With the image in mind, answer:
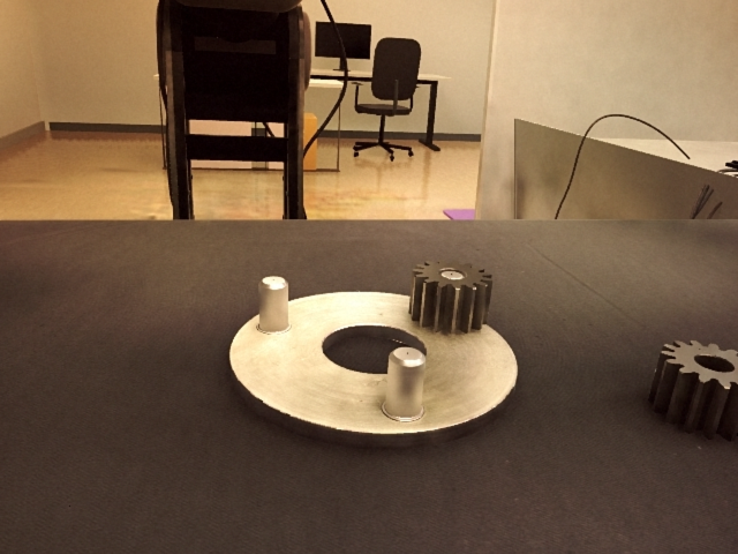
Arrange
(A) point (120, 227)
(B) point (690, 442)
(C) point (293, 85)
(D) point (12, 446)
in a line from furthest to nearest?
(C) point (293, 85) > (A) point (120, 227) > (B) point (690, 442) > (D) point (12, 446)

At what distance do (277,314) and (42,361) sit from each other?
0.110 meters

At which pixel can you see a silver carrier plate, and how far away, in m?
[481, 373], 0.271 m

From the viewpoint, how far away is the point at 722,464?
231mm

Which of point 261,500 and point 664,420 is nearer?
point 261,500

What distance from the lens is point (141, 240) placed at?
44.2 centimetres

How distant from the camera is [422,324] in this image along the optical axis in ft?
1.012

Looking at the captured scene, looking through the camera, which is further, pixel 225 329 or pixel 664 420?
pixel 225 329

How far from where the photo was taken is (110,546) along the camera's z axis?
0.587ft

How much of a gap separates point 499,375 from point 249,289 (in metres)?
0.170

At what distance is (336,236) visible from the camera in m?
0.478

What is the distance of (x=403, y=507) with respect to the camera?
0.658ft

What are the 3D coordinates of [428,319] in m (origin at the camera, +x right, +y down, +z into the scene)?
(0.031, 0.022, 0.308)

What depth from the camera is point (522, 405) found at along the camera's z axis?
26.2 cm

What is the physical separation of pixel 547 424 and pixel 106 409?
0.183 meters

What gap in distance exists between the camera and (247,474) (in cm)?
21.1

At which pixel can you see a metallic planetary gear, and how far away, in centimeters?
[464,300], 30.2 centimeters

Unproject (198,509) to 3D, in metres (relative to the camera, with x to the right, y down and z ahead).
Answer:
(-0.056, 0.076, 0.195)

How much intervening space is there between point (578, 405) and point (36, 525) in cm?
21.4
